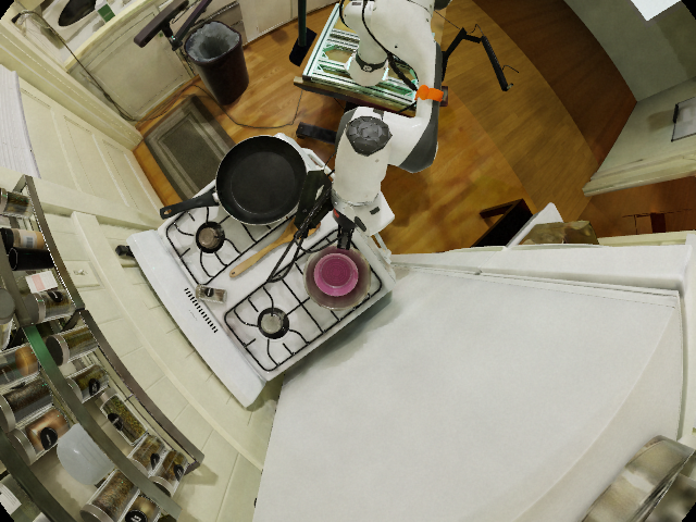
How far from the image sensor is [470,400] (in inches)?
12.97

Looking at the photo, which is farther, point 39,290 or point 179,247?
point 179,247

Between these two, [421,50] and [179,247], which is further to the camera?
[179,247]

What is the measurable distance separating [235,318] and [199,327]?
13.3 cm

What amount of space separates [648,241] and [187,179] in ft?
9.259

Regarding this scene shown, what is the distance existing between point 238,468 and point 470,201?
200.2cm

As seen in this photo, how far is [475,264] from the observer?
27.53 inches

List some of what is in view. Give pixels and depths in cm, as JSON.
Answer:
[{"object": "translucent white container", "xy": [88, 454], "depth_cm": 18.3}, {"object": "black side table", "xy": [498, 233], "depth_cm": 145.7}, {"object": "black pan", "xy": [262, 186], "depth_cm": 80.4}, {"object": "spice jar", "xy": [45, 393], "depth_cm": 19.2}]

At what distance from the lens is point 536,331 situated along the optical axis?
0.343 metres

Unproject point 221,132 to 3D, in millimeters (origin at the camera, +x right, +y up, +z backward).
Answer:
(-838, 852, -1677)

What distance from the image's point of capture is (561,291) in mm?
362

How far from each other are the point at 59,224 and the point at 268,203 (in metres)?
0.585

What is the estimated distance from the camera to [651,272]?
22.1 centimetres

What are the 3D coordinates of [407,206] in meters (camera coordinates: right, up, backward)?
(0.386, 0.357, -1.851)

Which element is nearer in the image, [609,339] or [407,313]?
[609,339]

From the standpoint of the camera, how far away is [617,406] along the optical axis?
0.161 metres

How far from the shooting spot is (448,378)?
1.325 feet

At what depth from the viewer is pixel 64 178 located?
684 mm
